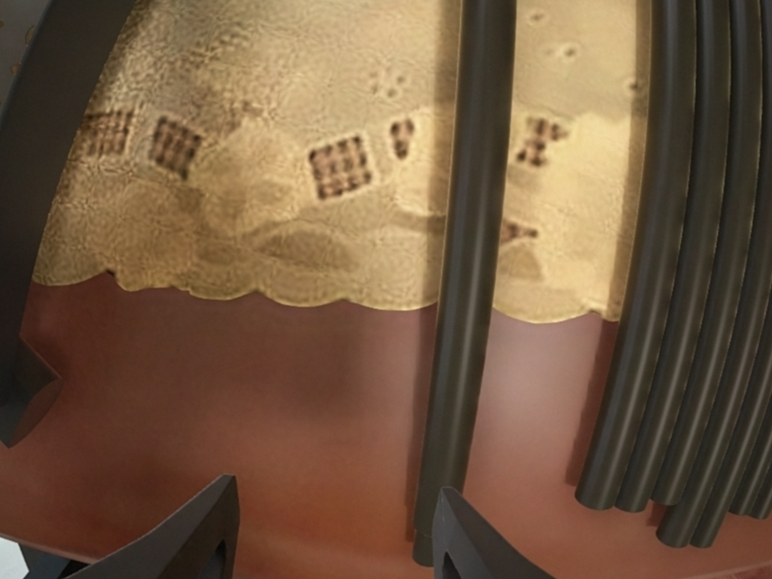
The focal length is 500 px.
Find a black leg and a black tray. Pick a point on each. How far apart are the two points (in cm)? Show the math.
Black leg: at (460, 316), depth ≈ 14.4 cm
Black tray: at (16, 378), depth ≈ 14.1 cm
Gap across the image ≈ 14.9 cm
Depth gap = 14.4 - 14.1 = 0.3 cm
Straight-line distance = √(gap across the image² + depth gap²) = √(14.9² + 0.3²) = 14.9 cm
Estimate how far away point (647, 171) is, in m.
0.141
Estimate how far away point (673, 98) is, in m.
0.130
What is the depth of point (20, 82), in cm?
8.5
